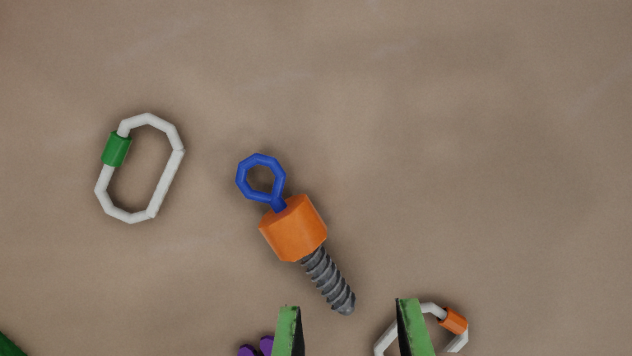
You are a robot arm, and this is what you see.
**Say which is more distant from the camera: the eye screw at pixel (285, 226) or point (368, 282). Answer in a sentence.**
It would be point (368, 282).

**How far does the white oval ring at pixel (117, 138) lie from the point of view of this shot? Answer in inches. Round it. Tell me briefly.**
7 inches.

**In the actual world, the white oval ring at pixel (117, 138) is how far from the eye screw at pixel (285, 226)? Answer in inches. Round it. Tell me briefly.**
Roughly 4 inches in a straight line.

**How far is it from point (397, 104) over to point (625, 53)? Answer in inches. Round it. Tell me briefly.**
~4 inches

**What's the camera depth reading for point (118, 94)? Answer in inches. Round it. Tell me briefly.**
7 inches, roughly.

